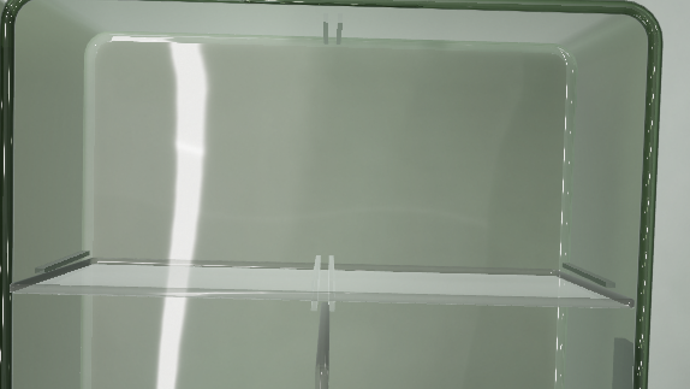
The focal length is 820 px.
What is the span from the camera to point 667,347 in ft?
0.646

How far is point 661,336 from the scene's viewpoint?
197 mm

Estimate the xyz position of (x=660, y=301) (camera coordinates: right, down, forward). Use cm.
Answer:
(7.5, 2.5, 19.7)

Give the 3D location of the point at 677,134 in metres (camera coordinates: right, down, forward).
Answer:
(0.078, -0.014, 0.195)

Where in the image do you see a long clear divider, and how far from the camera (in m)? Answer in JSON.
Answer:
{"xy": [529, 286], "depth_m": 0.171}

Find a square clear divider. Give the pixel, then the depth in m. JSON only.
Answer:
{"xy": [322, 371], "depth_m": 0.100}

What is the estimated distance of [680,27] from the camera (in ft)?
0.636

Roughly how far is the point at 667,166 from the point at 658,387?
0.053m

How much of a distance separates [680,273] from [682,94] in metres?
0.042

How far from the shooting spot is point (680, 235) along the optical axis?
19.6cm

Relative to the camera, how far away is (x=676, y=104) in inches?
7.66

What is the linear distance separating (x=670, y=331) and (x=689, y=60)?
64mm

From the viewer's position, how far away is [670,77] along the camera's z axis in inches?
7.65

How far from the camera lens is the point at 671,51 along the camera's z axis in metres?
0.194

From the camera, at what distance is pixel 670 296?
0.645 feet
